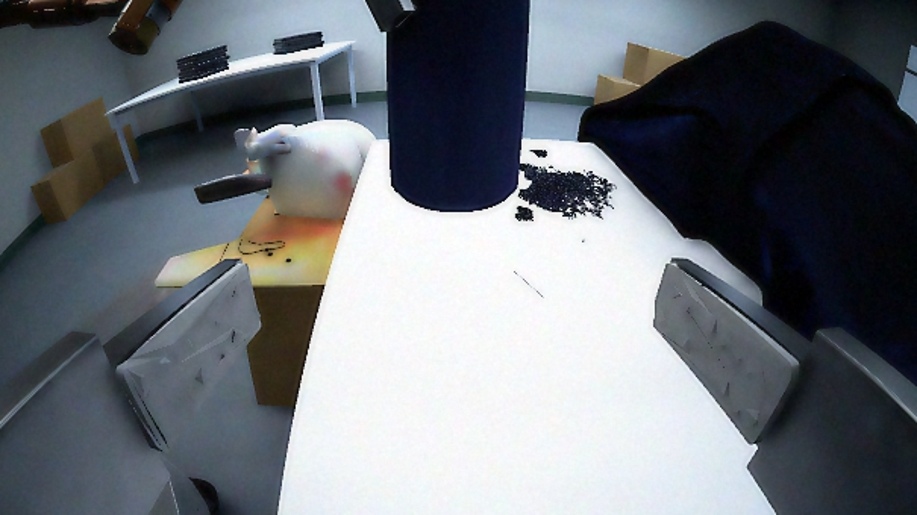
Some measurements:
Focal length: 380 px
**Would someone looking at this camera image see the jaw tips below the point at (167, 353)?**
No.

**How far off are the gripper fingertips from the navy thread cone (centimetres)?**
My estimate: 9.4cm.

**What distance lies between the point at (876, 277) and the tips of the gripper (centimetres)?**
I'd put it at 36.6cm.

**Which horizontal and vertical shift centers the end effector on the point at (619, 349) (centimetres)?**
Move 13.7cm to the right and 13.2cm down.

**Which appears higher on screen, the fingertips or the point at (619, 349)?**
In the 2D image, the fingertips appear higher than the point at (619, 349).

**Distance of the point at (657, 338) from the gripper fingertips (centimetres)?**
It's 28.8cm.

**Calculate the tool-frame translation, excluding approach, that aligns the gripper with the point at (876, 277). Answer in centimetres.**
You'd move 35.4cm to the right and 3.0cm down.

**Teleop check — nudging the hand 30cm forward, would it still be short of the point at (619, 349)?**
no

